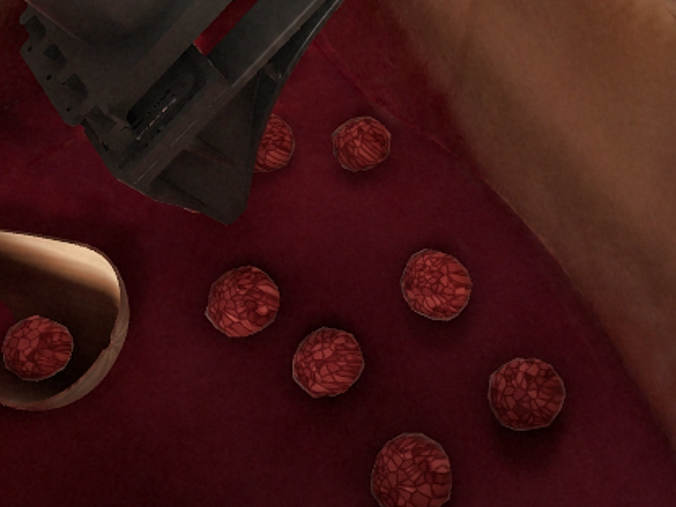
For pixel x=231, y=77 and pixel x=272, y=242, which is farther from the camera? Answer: pixel x=272, y=242
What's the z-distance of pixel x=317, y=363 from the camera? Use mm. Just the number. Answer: 296
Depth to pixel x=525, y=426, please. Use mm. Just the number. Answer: 277
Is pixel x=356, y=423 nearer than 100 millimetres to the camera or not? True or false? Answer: False
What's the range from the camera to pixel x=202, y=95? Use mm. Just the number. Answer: 253
